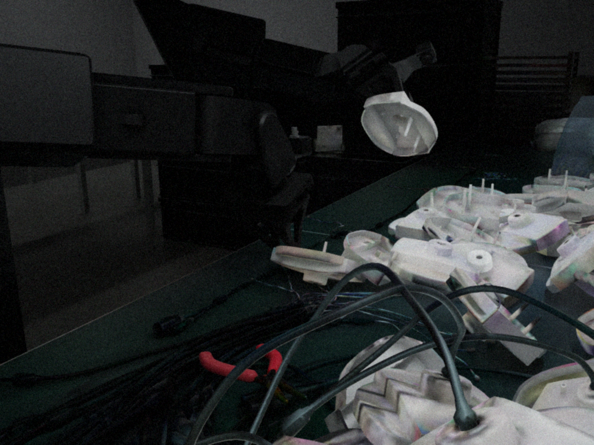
Q1. What's the depth to the plastic housing at (309, 260) in centimetres? No need to be exact. Tell me briefly.
A1. Roughly 70 centimeters.

Q2. How far into the scene is the point at (116, 398), counting from the camera in centimetres? No need to be exact. Tell me briefly.
A2. Approximately 48 centimeters.

Q3. Camera distance of the point at (457, 64) in centimetres? No need to be exact. Answer in a sentence.
A3. It's roughly 219 centimeters from the lens.

Q4. How far does the point at (503, 134) lie from the point of view of this shot in centimetres? No need to be exact. Answer in a sentence.
A4. The camera is 199 centimeters from the point at (503, 134).

Q5. The point at (257, 37) is how far from the camera in centimetres? No need to be exact. Tell me briefly.
A5. Maybe 99 centimeters.

Q6. What's the depth of the point at (83, 318) in this frame in centimetres? No need to be exact. Answer in a sentence.
A6. It's about 238 centimeters away.

Q7. Compute the depth of the point at (8, 230) in camera coordinates. [centimetres] No need to be exact. Tell me briefly.
A7. About 80 centimeters from the camera.

Q8. How far is the point at (361, 13) away from the plastic housing at (309, 260) in centimetres? No need to be exact. Tell me briefly.
A8. Close to 189 centimeters.

